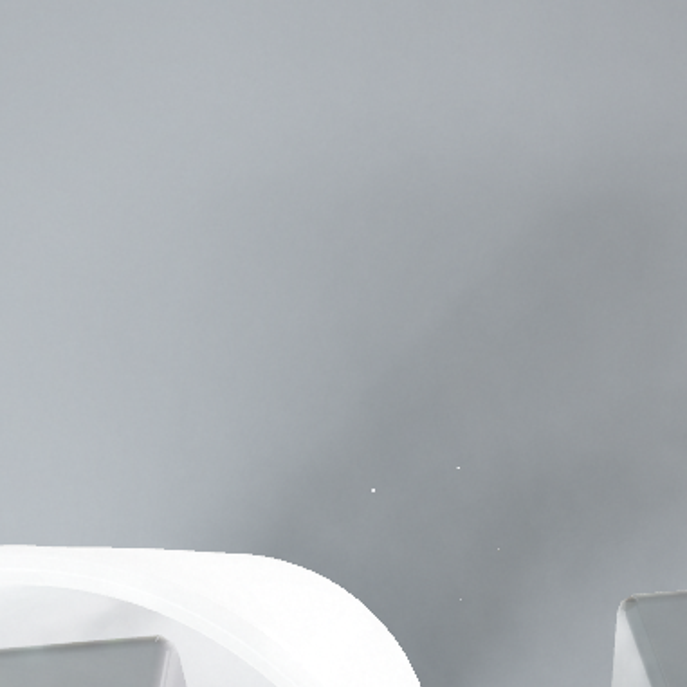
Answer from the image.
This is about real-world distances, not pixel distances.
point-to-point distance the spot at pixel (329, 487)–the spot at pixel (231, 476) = 21 millimetres.
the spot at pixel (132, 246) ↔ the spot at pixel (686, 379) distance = 124 millimetres.
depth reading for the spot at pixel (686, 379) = 325 millimetres.
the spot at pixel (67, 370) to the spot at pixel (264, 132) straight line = 68 millimetres.
